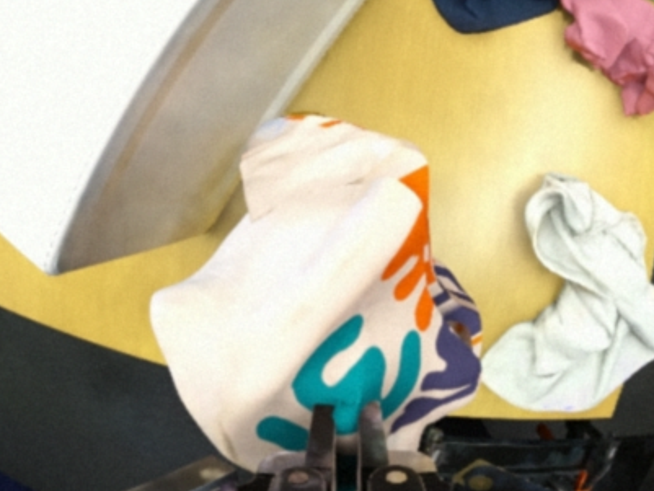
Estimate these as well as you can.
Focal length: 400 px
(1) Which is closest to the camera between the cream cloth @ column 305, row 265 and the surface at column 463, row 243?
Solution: The cream cloth @ column 305, row 265
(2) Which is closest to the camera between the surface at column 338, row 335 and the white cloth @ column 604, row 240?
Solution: The surface at column 338, row 335
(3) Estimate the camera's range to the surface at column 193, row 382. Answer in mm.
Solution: ~122 mm
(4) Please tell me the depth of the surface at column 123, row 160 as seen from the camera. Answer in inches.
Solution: ~7.6 in
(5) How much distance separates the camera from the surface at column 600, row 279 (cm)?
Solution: ~36.7 cm
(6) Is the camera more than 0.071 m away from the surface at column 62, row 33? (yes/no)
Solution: Yes
